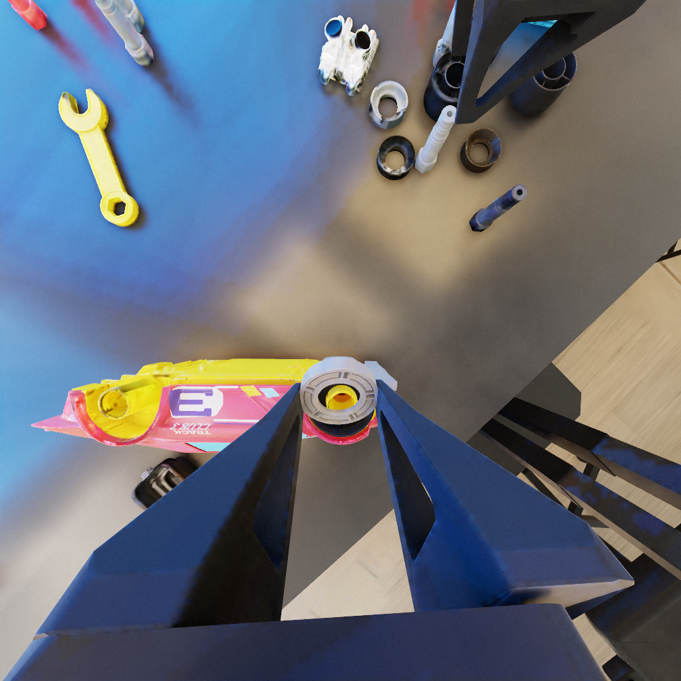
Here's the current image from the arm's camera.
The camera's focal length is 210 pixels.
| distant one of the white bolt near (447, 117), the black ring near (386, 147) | black ring |
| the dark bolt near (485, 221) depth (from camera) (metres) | 0.213 |
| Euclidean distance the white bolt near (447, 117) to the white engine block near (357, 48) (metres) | 0.120 |
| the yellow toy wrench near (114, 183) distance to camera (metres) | 0.219 |
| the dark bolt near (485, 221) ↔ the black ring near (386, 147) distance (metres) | 0.129 |
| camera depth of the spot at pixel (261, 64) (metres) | 0.217 |
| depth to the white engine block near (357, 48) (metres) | 0.198 |
